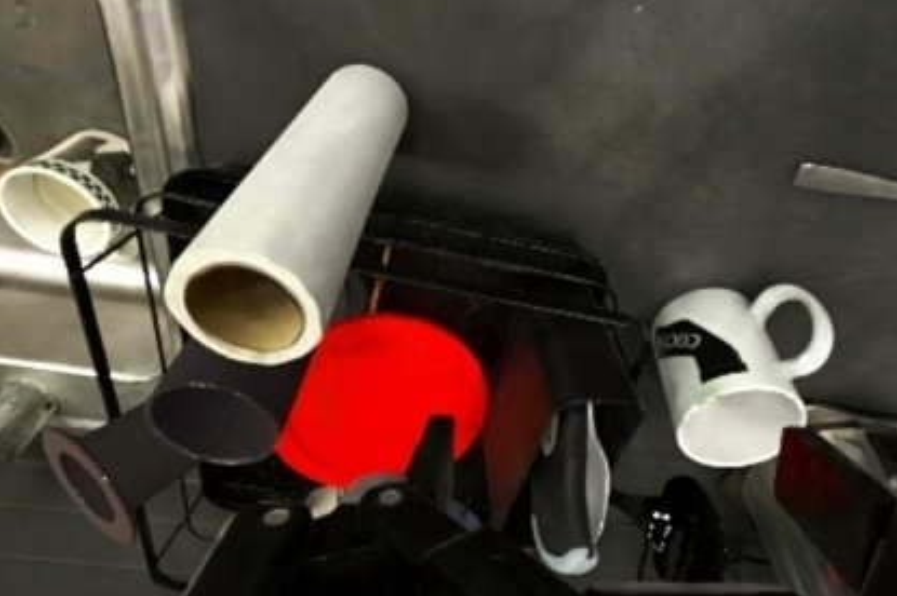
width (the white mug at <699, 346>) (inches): 3.9
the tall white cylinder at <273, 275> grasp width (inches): 2.0
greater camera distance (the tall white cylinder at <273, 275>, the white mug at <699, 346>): white mug
